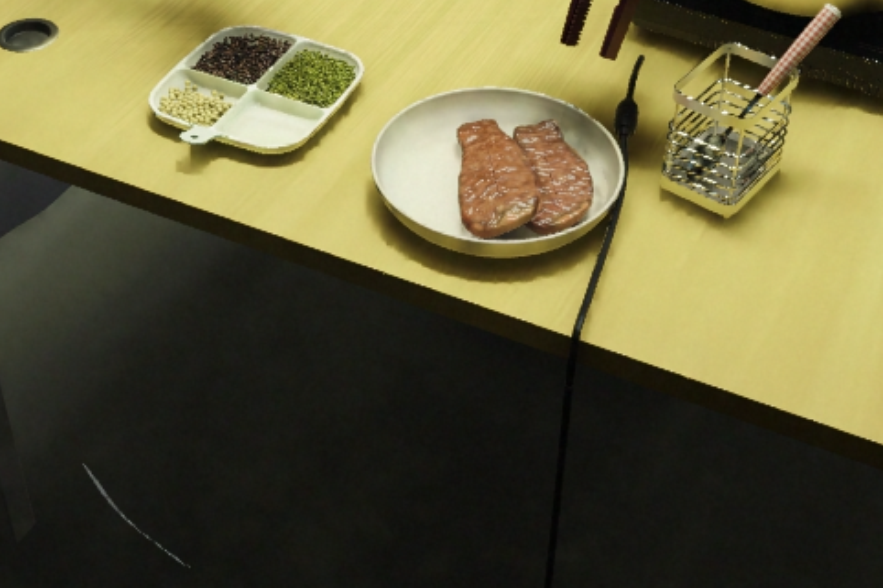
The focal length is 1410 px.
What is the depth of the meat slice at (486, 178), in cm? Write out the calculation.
Physical size: about 6.6 cm
Edge pixels: (458, 179), (536, 177)
Size in the image = sqrt((536 - 458)^2 + (179 - 177)^2) = 78 px
Depth = focal length * physical size / size in the image = 1410 * 6.6 / 78 = 119.3 cm
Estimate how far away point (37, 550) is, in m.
1.781
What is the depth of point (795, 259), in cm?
112.6
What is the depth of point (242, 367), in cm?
203.1
